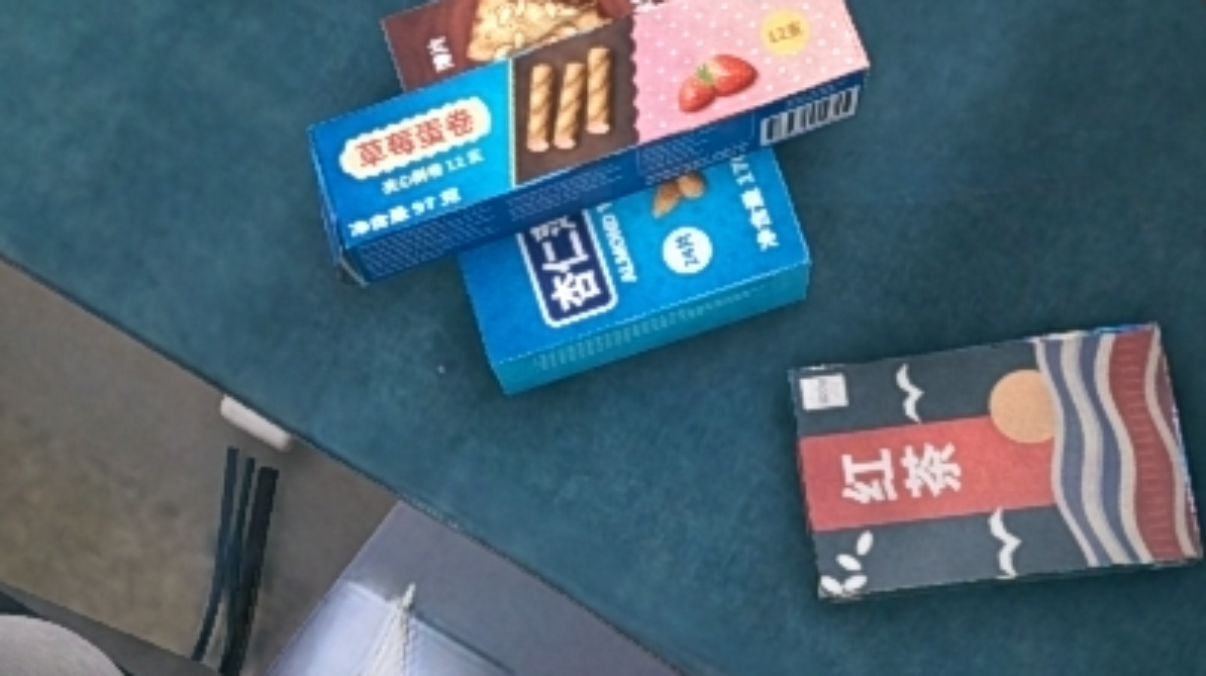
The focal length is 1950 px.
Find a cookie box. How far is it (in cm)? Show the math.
Pixel: (743, 240)
Endpoints: (479, 324), (796, 218)
Apparent size = √((796 − 479)² + (324 − 218)²) = 334 px
Real size ≈ 13.2 cm
Distance from the camera = focal length × real size ÷ apparent size = 1950 × 13.2 ÷ 334 = 77.1 cm
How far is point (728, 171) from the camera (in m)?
0.777
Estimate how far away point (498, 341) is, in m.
0.776
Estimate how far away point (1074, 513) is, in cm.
76.1
